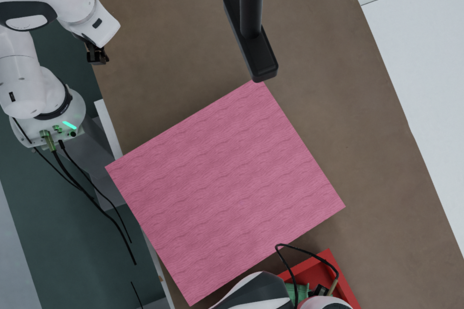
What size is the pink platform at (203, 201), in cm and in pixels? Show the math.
Actual size ≈ 48.2 cm
Opposite edges: (147, 236), (302, 141)
Apparent size = √((302 − 147)² + (236 − 141)²) = 182 px
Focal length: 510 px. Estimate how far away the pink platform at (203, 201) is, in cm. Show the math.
Distance from the camera = focal length × actual size ÷ apparent size = 510 × 48.2 ÷ 182 = 135.1 cm
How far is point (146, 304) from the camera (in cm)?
211.0
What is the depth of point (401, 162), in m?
1.47
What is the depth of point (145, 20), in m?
1.50
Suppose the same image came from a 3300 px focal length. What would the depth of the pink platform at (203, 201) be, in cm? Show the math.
Distance from the camera = focal length × actual size ÷ apparent size = 3300 × 48.2 ÷ 182 = 874.0 cm
